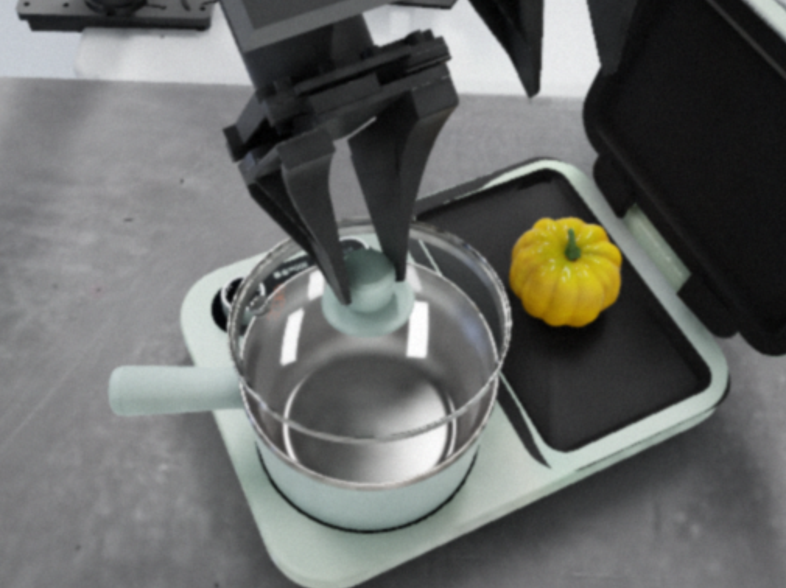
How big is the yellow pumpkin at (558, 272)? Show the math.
Actual size ≈ 7.7 cm
Endpoints: (510, 272), (619, 272)
Size in the image = 619 − 510 = 109 px
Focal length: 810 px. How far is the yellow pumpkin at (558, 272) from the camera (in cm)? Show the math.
Depth = focal length × actual size ÷ size in the image = 810 × 7.7 ÷ 109 = 57.2 cm
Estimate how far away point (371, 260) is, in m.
0.415
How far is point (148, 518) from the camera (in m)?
0.579
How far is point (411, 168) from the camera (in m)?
0.365
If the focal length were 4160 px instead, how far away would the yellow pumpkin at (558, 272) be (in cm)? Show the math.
Depth = focal length × actual size ÷ size in the image = 4160 × 7.7 ÷ 109 = 293.9 cm
